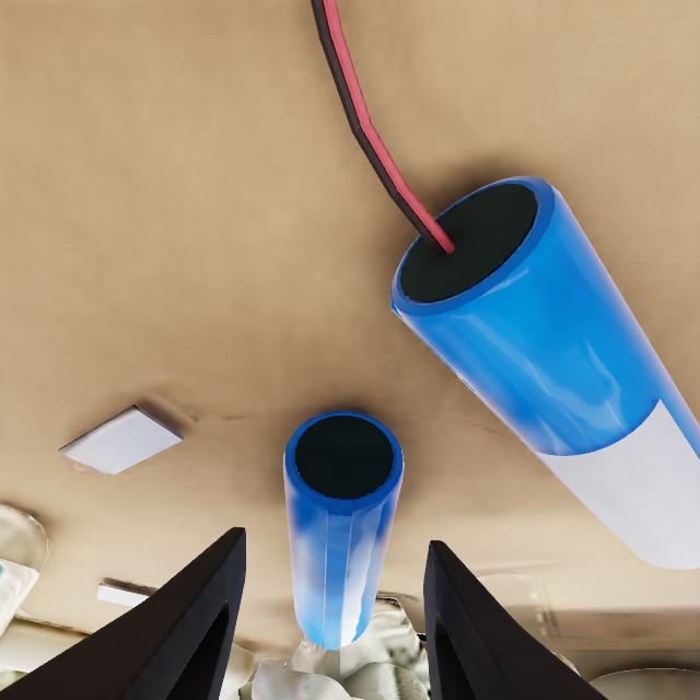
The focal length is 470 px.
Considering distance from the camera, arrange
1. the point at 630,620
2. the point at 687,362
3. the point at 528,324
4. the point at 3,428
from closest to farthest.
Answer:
the point at 528,324 → the point at 687,362 → the point at 3,428 → the point at 630,620

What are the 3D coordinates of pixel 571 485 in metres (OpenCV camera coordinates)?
(0.033, 0.020, 0.070)

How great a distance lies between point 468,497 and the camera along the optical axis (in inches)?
4.45

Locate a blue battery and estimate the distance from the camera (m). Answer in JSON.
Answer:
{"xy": [330, 561], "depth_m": 0.089}

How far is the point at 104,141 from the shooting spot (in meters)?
0.061

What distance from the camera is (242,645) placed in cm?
20.3

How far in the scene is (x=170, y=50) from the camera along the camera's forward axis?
54mm

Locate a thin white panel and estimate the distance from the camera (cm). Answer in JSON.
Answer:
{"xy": [96, 451], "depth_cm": 10.4}

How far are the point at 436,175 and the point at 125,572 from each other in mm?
161

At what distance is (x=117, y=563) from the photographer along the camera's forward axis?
151 mm

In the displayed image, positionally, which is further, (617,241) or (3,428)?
(3,428)

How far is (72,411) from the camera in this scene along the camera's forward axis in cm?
9.9

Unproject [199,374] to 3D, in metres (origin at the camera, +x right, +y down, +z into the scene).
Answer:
(-0.029, 0.005, 0.089)

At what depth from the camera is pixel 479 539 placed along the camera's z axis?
0.127m

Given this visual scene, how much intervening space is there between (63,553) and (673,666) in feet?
0.769

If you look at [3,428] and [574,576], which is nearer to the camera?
[3,428]

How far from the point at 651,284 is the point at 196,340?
0.245 feet

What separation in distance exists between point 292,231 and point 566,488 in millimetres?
86

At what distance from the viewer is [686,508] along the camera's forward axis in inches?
2.72
